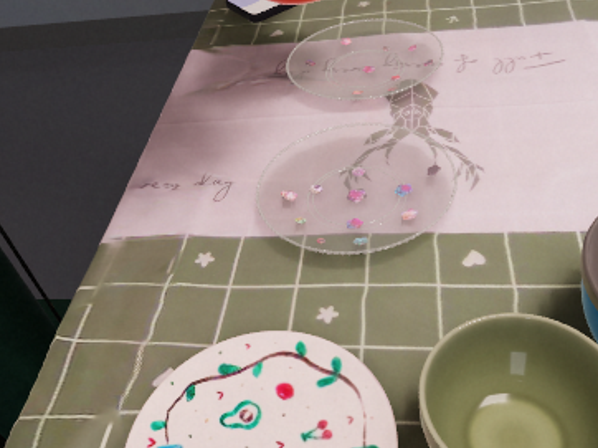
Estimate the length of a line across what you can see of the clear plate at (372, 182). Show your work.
True span: about 14.6 cm
Edges: (256, 188), (457, 188)
Span in the image = 457 - 256 = 201 px
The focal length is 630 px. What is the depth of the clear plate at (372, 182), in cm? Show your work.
Depth = focal length * true span / span in the image = 630 * 14.6 / 201 = 45.8 cm
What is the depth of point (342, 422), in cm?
33.3
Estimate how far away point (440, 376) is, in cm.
31.8
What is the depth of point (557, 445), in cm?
30.7
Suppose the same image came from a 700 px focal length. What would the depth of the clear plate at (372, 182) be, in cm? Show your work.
Depth = focal length * true span / span in the image = 700 * 14.6 / 201 = 50.8 cm
